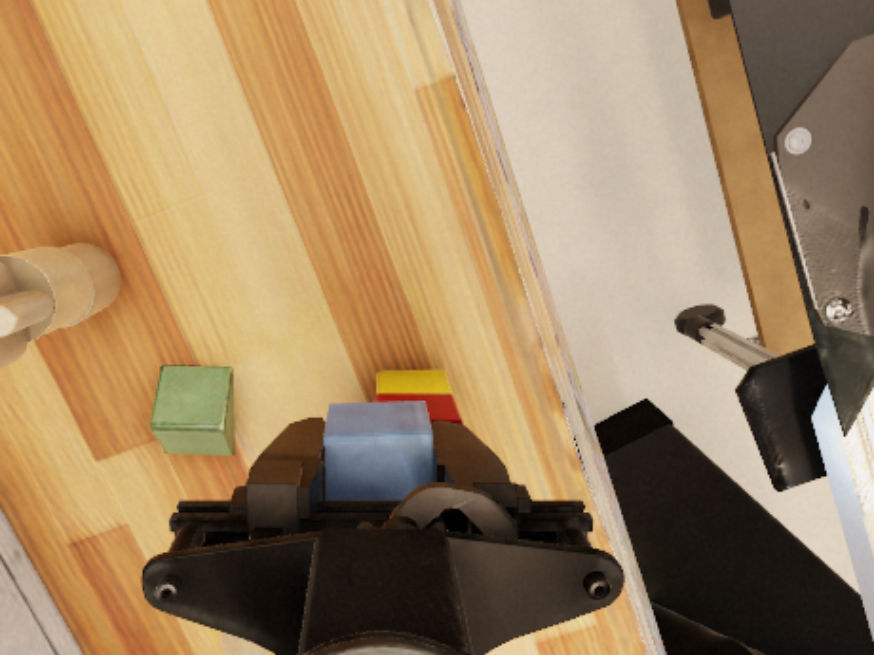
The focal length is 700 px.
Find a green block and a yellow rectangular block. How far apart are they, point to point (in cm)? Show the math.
Green block: at (196, 424), depth ≈ 27.9 cm
Yellow rectangular block: at (390, 384), depth ≈ 27.6 cm
Gap in the image plane ≈ 7.9 cm
Depth gap = 27.9 − 27.6 = 0.3 cm
Distance = √(gap in the image plane² + depth gap²) = √(7.9² + 0.3²) = 7.9 cm
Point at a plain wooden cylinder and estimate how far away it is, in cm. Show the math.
Location: (56, 268)
Opposite edges: (35, 248), (64, 324)
Size in the image = √((64 − 35)² + (324 − 248)²) = 81 px
Physical size ≈ 2.7 cm
Distance from the camera = focal length × physical size / size in the image = 700 × 2.7 / 81 = 23.3 cm
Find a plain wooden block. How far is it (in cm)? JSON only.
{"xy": [105, 274], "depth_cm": 26.7}
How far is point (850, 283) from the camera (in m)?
0.258
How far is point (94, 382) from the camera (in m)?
0.295
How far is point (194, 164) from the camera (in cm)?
27.2
